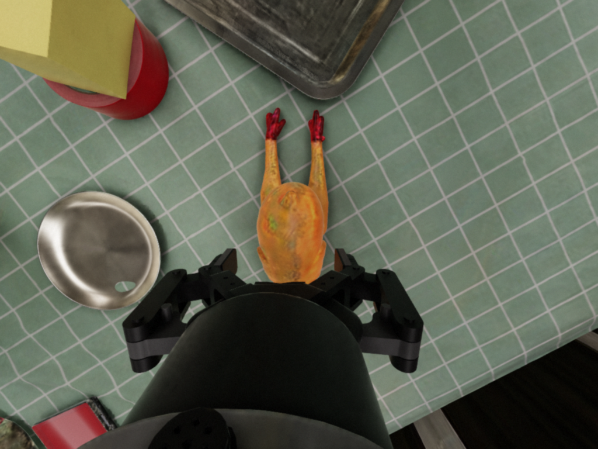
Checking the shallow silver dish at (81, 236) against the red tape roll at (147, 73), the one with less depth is the red tape roll.
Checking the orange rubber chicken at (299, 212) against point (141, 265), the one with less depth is the orange rubber chicken at (299, 212).
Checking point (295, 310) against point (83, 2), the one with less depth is point (295, 310).
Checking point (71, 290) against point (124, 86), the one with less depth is point (124, 86).
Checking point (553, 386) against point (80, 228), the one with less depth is point (80, 228).
